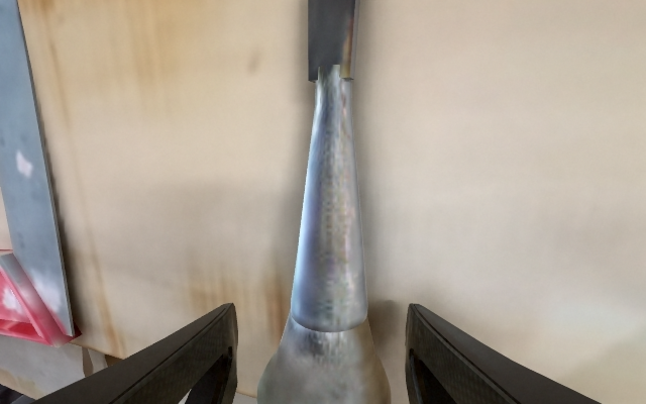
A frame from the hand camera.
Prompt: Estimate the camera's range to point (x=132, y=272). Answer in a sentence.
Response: The camera is 132 mm from point (x=132, y=272).

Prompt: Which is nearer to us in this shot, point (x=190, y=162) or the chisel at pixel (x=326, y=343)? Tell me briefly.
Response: The chisel at pixel (x=326, y=343), by the look of it.

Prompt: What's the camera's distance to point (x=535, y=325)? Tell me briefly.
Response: Roughly 84 mm.

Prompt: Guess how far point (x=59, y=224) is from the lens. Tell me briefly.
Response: Estimated at 141 mm.

